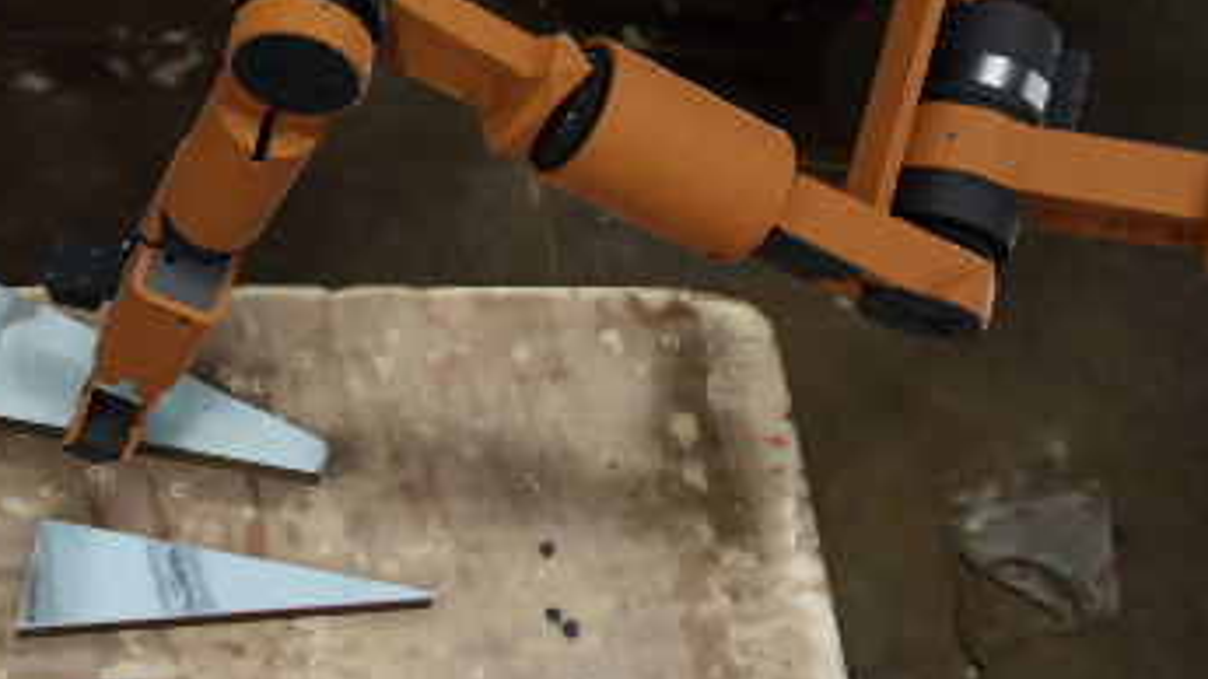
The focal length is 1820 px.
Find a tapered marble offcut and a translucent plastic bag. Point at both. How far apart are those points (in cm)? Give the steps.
Tapered marble offcut: pixel (99, 565), depth ≈ 93.4 cm
Translucent plastic bag: pixel (1038, 547), depth ≈ 210.6 cm
Offset in the image plane ≈ 85.6 cm
Depth offset = 210.6 - 93.4 = 117.2 cm
Straight-line distance = √(offset in the image plane² + depth offset²) = √(85.6² + 117.2²) = 145.1 cm
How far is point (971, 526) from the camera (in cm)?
209.7
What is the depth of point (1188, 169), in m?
0.75
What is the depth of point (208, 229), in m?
0.73
